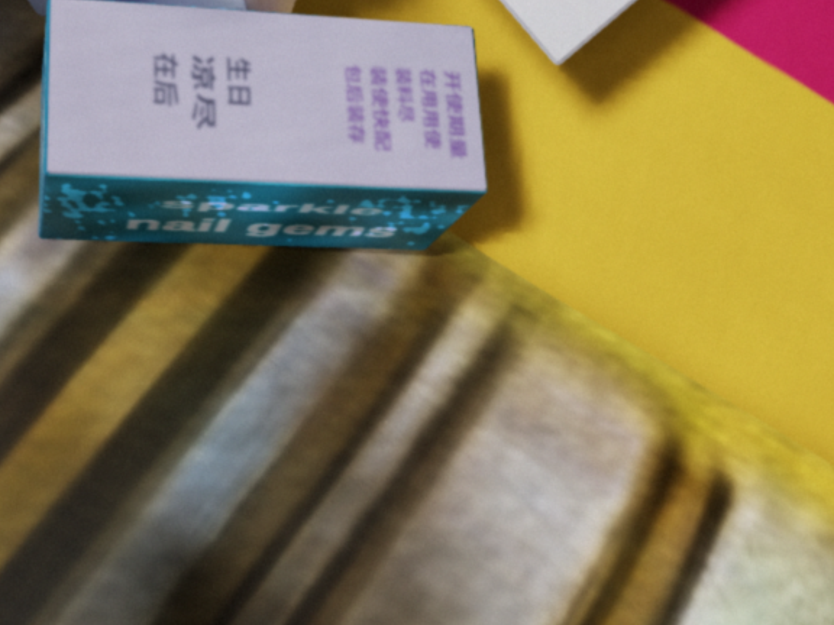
Q1. Please tell me the depth of the teal box near x=403, y=128 as seen from the camera. Answer in a sentence.
A1. Its depth is about 19.0 cm.

Q2. how long is the teal box near x=403, y=128
Tell me briefly.
A2. Approximately 6.7 cm.

